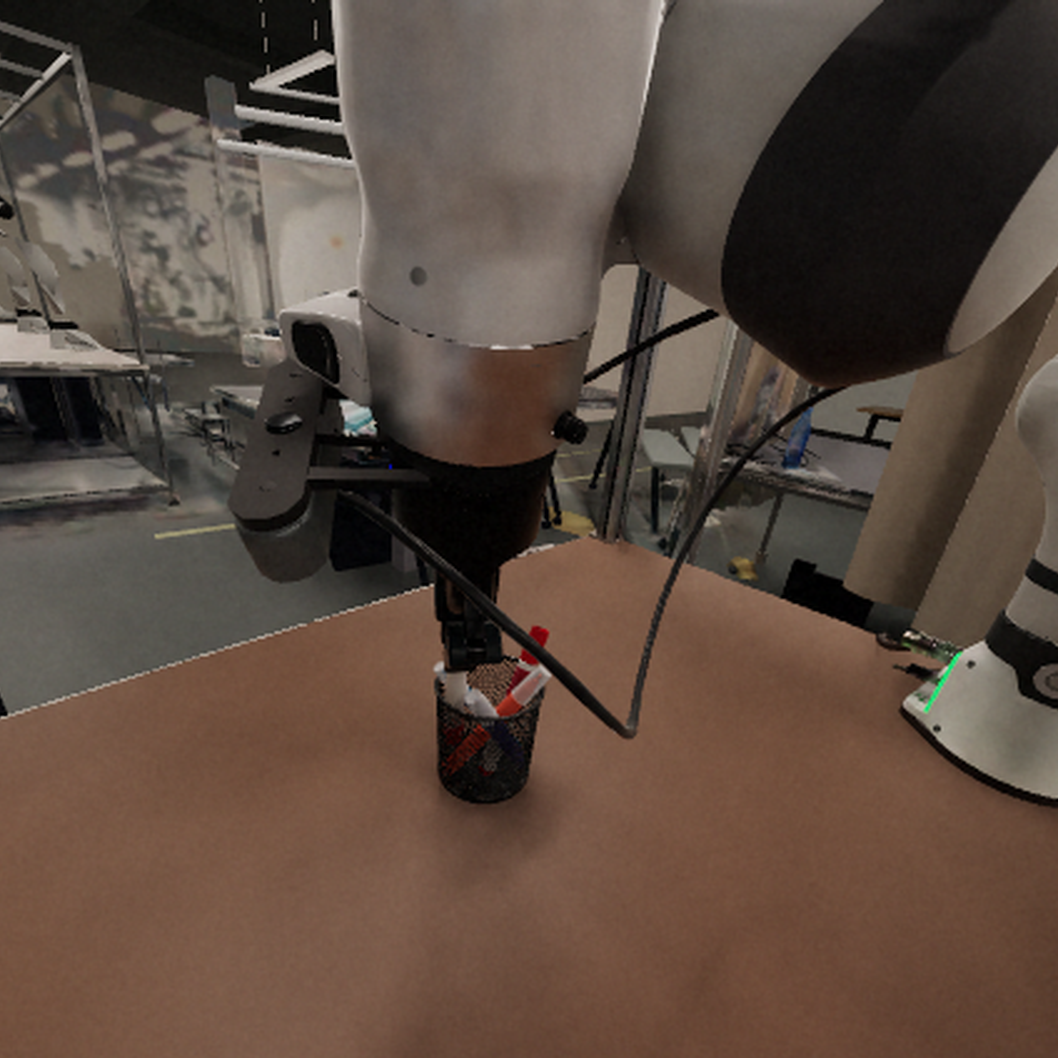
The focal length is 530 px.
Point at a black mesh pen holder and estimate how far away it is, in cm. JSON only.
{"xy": [452, 784], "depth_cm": 45.6}
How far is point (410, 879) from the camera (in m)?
0.38
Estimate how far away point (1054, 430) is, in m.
0.46
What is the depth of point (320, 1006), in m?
0.30
